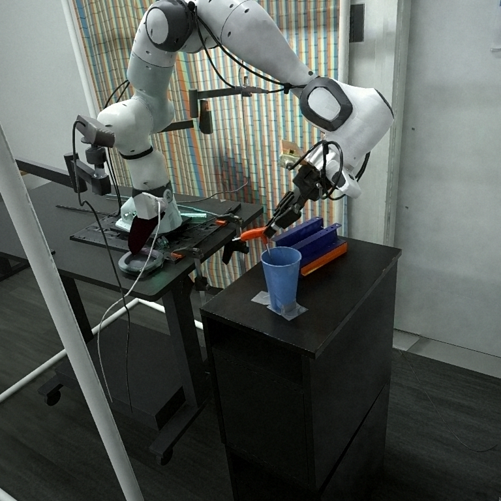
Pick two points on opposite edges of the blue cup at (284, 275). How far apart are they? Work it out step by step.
Actual span ≈ 13.1 cm
Edge pixels: (278, 247), (291, 302)
Apparent span = √((291 - 278)² + (302 - 247)²) = 57 px
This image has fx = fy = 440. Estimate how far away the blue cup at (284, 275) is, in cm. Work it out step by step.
Depth = focal length · actual span / apparent span = 440 · 13.1 / 57 = 101.1 cm
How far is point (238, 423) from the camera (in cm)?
118.4
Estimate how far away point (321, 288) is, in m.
1.09
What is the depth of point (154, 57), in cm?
107.2
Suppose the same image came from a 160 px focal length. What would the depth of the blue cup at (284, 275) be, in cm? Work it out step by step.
Depth = focal length · actual span / apparent span = 160 · 13.1 / 57 = 36.8 cm
